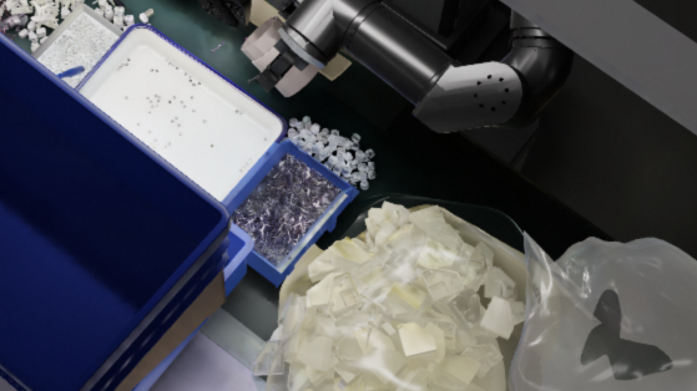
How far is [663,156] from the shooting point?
124.99 inches

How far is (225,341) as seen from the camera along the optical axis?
220.3 centimetres

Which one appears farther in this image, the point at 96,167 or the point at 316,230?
the point at 316,230

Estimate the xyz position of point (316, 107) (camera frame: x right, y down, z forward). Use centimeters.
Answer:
(-4.9, -13.3, 234.8)

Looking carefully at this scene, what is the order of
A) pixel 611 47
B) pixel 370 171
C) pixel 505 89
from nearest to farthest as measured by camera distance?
pixel 611 47 < pixel 505 89 < pixel 370 171

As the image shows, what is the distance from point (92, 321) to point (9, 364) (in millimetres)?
189

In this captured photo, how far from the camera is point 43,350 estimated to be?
184.6cm

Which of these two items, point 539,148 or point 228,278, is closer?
point 228,278

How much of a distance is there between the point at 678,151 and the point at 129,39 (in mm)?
1316

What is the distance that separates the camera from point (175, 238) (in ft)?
6.261

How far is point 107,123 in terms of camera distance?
70.92 inches

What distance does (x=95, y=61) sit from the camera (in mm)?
2349

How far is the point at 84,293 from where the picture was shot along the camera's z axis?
1875 mm

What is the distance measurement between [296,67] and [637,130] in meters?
1.145

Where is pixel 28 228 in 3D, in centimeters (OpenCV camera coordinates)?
(-39.4, 4.1, 190.3)

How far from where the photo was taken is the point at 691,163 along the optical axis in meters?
3.172

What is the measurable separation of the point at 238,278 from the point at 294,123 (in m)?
0.263
